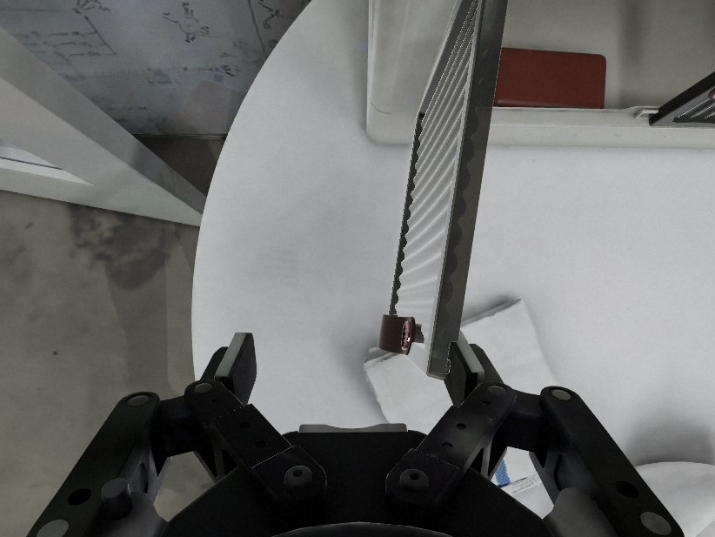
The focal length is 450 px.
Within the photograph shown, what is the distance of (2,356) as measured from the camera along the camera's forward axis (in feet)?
3.674

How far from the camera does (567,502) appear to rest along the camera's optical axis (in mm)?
105

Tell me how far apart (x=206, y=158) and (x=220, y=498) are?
118.9 cm

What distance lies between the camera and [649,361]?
1.379ft

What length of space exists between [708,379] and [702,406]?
2.5 centimetres

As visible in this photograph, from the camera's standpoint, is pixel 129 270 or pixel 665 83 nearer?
pixel 665 83

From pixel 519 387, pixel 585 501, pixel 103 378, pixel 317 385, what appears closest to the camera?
pixel 585 501

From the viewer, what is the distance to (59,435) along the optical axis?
1105 millimetres

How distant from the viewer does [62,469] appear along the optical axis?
3.598 feet

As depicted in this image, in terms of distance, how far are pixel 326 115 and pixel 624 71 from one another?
28.2 centimetres

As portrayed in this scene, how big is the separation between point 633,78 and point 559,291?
21.1 centimetres

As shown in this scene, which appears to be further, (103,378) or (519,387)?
(103,378)

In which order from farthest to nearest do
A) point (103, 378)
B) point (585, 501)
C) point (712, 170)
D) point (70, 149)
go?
point (103, 378), point (70, 149), point (712, 170), point (585, 501)

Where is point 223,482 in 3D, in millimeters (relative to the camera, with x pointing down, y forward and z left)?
(51, 104, 32)

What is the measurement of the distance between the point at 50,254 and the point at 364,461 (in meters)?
1.304

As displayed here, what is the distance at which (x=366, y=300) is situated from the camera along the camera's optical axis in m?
0.420

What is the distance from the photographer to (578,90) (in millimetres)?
398

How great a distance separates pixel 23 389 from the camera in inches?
43.83

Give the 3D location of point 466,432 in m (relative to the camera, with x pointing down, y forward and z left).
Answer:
(0.043, 0.119, -0.029)

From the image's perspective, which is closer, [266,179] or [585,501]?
[585,501]

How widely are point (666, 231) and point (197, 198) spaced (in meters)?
0.787

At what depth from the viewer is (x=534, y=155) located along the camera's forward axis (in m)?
0.437

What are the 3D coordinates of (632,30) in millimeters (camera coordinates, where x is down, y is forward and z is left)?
(-222, 443, -257)
